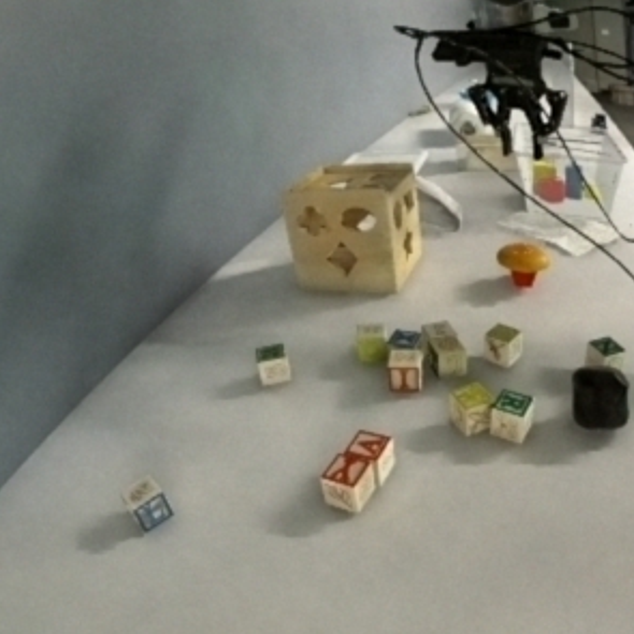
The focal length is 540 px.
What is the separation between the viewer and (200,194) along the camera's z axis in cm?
82.8

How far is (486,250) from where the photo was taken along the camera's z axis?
795 millimetres

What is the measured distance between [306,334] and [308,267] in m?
0.123

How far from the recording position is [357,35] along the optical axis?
147.6 centimetres

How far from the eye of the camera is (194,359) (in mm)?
641

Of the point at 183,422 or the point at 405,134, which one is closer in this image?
the point at 183,422

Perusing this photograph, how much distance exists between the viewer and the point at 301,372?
57.8 centimetres

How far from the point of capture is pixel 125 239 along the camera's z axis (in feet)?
2.221

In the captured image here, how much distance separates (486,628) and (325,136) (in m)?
1.169

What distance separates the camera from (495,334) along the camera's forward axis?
0.534 meters

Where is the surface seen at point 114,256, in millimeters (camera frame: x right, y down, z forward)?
(-252, -85, 659)

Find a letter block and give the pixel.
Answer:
(351, 473)

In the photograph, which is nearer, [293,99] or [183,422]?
[183,422]

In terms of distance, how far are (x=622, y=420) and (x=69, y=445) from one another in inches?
21.55

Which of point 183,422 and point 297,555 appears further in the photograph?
point 183,422

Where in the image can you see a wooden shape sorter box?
[383,254]

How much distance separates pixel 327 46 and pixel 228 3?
1.501ft

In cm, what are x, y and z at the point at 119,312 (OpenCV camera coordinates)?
(-25.1, -1.2, 66.9)

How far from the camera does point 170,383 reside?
604 millimetres
